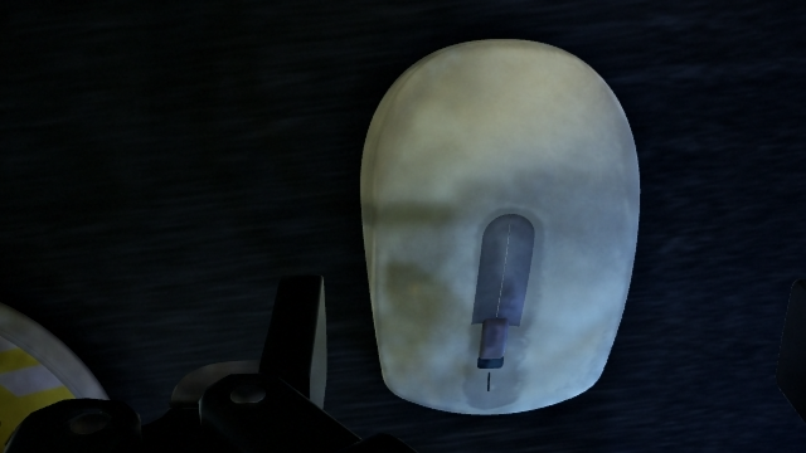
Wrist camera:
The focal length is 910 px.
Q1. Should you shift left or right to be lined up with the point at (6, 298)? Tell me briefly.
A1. The point at (6, 298)? left.

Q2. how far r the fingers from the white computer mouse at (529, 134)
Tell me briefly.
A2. Around 0.03 m, I'd say.

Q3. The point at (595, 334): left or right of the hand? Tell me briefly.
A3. Right, I think.

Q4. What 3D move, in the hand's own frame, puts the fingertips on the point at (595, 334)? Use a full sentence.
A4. Shift 0.02 m to the right, 0.02 m down and 0.03 m forward.

